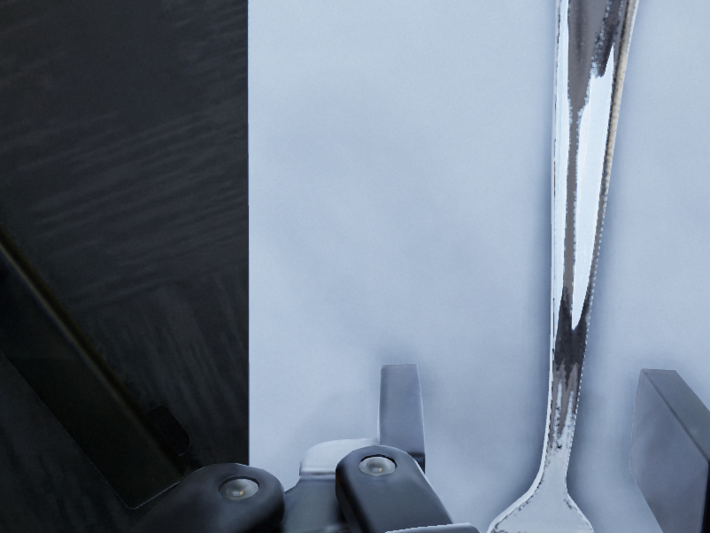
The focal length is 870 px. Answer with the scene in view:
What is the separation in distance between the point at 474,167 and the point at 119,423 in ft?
2.288

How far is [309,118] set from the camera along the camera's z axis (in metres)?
0.166

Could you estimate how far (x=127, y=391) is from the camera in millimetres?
812

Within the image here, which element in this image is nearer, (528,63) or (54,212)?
(528,63)

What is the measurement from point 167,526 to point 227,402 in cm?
78.6

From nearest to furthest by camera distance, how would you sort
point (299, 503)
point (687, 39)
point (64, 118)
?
point (299, 503) → point (687, 39) → point (64, 118)

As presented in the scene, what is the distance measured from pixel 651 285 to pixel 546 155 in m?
0.034

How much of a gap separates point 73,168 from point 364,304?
0.694 m

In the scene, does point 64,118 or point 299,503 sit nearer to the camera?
point 299,503

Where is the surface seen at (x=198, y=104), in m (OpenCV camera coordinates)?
(-0.141, -0.146, 0.790)

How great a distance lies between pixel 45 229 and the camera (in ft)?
2.730

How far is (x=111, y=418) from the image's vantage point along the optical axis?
80.3 cm

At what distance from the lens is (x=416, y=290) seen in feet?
0.576

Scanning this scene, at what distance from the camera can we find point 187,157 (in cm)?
80.5

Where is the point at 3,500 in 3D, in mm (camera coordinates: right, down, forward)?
(-362, 241, 923)

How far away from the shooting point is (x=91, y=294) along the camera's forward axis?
850mm

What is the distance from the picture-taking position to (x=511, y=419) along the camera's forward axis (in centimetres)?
18.3
